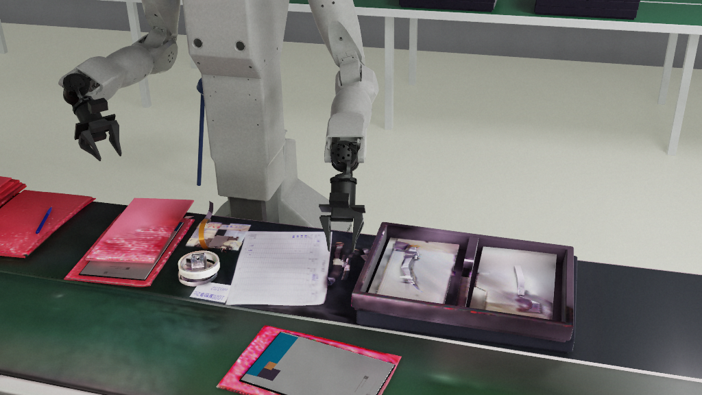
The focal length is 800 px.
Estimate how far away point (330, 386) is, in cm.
146.3
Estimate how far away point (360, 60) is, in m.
2.203
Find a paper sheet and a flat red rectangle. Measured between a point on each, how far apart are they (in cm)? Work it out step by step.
Paper sheet: pixel (258, 265), depth ≈ 181.0 cm
Flat red rectangle: pixel (157, 268), depth ≈ 180.5 cm
Gap in the image plane ≈ 22.7 cm
Depth gap = 181.0 - 180.5 = 0.5 cm
Distance = √(gap in the image plane² + depth gap²) = √(22.7² + 0.5²) = 22.7 cm
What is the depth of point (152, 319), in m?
1.659
